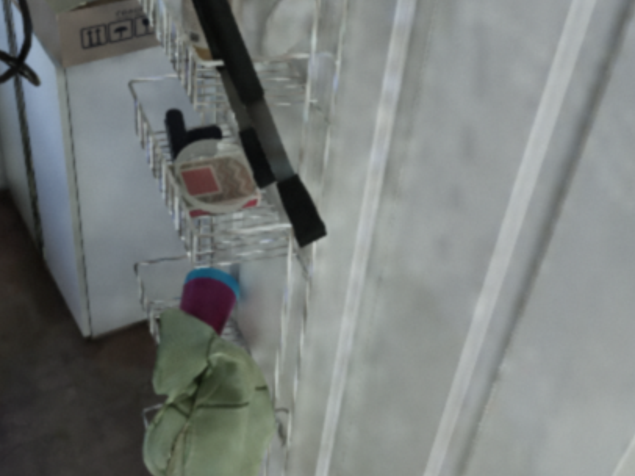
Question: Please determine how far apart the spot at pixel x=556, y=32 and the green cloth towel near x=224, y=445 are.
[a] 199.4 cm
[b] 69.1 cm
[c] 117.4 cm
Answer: b

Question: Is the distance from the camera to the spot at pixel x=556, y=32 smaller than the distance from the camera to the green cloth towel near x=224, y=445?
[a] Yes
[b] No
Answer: a

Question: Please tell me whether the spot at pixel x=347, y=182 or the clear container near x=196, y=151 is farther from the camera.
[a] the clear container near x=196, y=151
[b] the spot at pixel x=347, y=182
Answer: a

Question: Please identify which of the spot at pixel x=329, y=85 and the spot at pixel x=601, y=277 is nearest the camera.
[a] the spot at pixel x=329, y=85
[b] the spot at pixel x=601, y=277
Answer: b

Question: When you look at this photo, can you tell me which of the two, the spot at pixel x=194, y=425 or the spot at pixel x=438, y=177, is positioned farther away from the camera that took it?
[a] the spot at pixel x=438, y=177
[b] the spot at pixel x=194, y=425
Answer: b

